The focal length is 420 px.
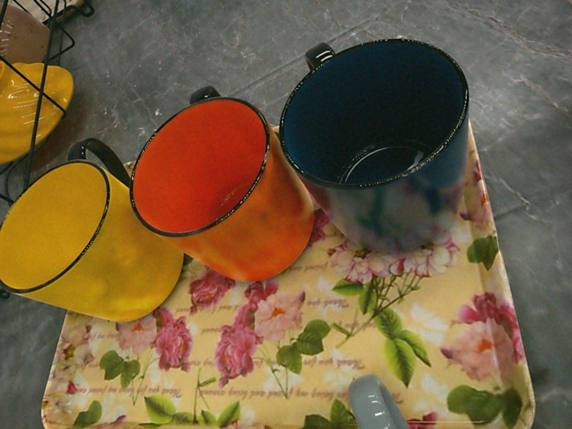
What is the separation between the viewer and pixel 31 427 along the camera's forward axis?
29.8 cm

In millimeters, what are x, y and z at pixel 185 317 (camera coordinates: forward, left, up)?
(286, 69, -71)

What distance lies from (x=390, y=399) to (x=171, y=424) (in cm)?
14.3

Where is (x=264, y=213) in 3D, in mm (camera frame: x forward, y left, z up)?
(217, 11, 0)

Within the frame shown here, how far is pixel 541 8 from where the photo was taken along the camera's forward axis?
0.297 metres

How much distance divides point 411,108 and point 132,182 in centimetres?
16.9

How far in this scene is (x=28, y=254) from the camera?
27.9 cm

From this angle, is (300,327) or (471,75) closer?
(300,327)

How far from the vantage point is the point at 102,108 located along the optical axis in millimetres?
452

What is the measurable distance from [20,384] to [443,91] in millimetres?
359

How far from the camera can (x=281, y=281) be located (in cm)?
27.1

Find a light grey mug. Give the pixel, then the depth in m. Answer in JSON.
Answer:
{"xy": [363, 398], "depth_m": 0.159}

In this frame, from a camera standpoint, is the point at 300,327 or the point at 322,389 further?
the point at 300,327

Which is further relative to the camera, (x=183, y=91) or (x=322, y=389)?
(x=183, y=91)

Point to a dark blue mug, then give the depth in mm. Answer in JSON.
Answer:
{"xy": [403, 99], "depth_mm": 245}

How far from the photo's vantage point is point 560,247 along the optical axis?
0.223m

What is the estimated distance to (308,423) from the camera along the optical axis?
22.5cm

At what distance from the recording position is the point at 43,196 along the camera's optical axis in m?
0.283

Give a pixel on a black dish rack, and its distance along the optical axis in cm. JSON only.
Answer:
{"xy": [29, 160], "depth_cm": 34.2}

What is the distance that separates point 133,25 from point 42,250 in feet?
1.111

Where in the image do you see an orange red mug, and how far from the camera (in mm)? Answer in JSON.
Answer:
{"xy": [215, 185], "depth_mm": 301}
